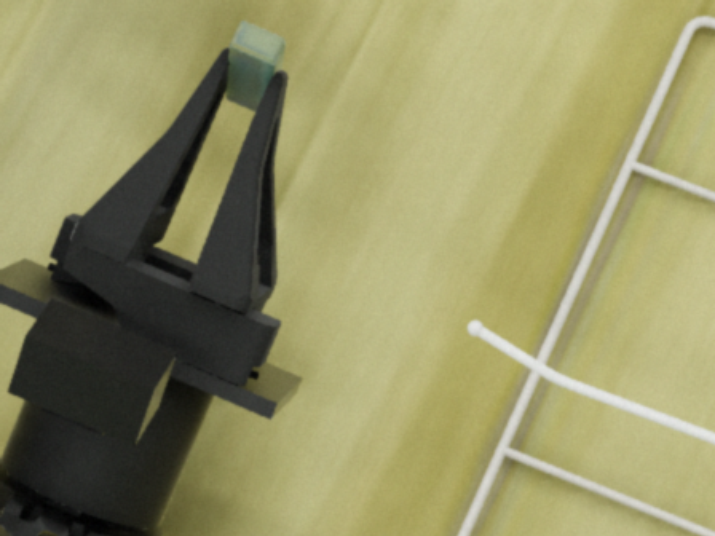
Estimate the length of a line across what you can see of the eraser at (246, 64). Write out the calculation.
Actual size ≈ 1.6 cm
Opposite edges: (228, 57), (273, 76)
Apparent size = √((273 - 228)² + (76 - 57)²) = 49 px
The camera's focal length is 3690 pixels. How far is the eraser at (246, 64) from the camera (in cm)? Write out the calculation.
Distance = focal length × actual size / apparent size = 3690 × 1.6 / 49 = 120.5 cm
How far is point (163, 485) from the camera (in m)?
1.210
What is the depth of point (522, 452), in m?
1.346
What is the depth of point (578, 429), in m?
1.349
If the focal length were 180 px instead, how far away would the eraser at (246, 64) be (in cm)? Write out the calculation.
Distance = focal length × actual size / apparent size = 180 × 1.6 / 49 = 5.9 cm
